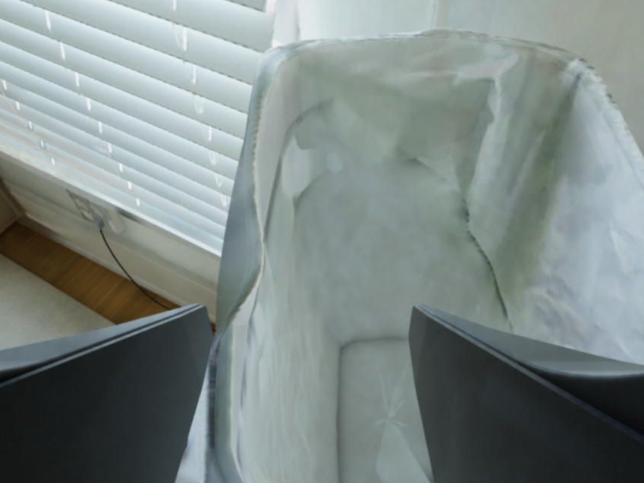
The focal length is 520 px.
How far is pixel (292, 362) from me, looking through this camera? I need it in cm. 36.8
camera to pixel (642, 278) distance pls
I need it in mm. 233
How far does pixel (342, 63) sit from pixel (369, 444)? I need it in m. 0.319
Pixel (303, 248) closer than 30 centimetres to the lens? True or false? False
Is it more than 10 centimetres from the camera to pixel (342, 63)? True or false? True
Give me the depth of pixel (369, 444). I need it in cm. 45.3
